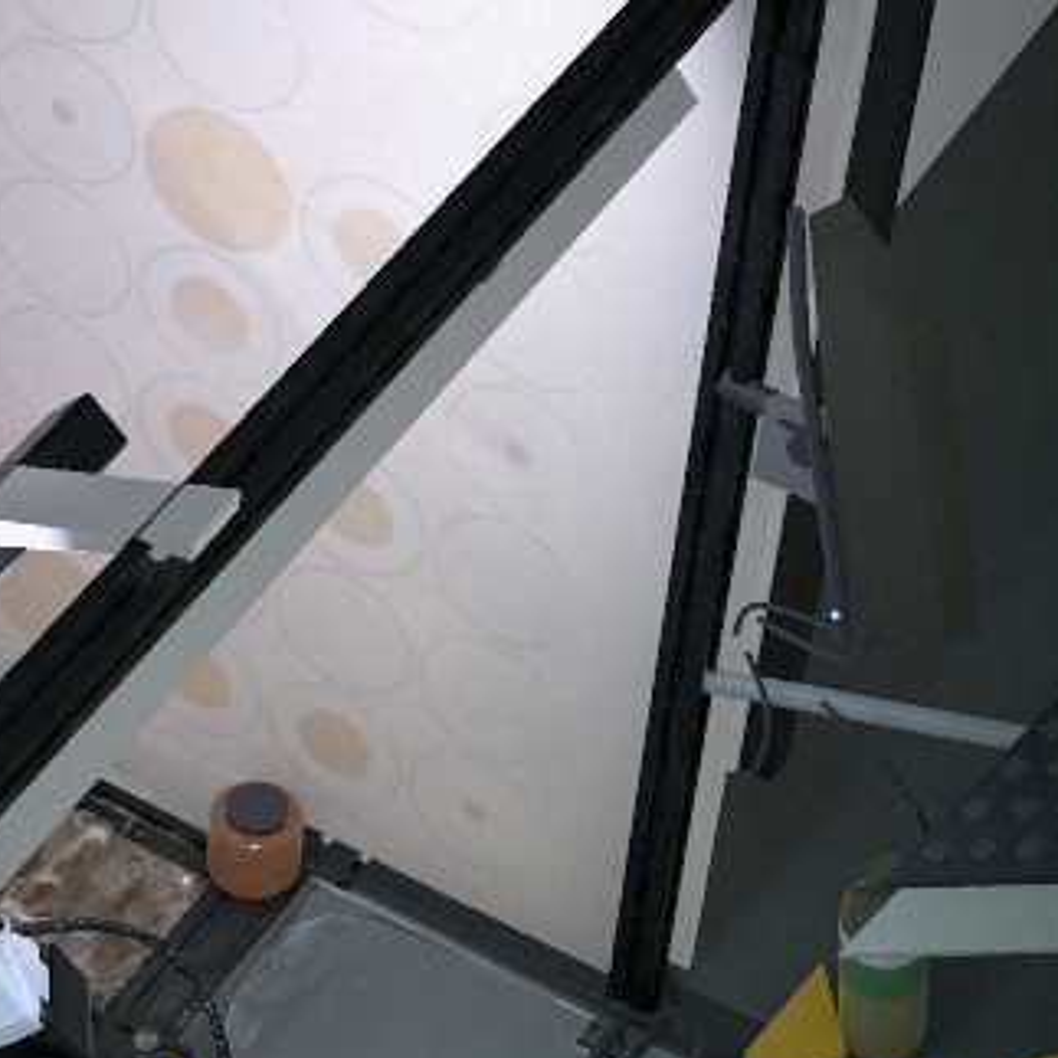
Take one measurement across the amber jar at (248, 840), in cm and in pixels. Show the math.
True size ≈ 6.1 cm
Edge pixels: (209, 840), (300, 840)
Apparent size = 300 − 209 = 91 px
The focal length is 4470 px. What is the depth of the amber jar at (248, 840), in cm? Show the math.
Depth = focal length × true size / apparent size = 4470 × 6.1 / 91 = 299.6 cm
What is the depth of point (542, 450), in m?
2.727
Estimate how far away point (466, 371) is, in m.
2.720
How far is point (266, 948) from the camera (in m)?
3.011
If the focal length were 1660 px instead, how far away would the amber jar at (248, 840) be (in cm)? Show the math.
Depth = focal length × true size / apparent size = 1660 × 6.1 / 91 = 111.3 cm
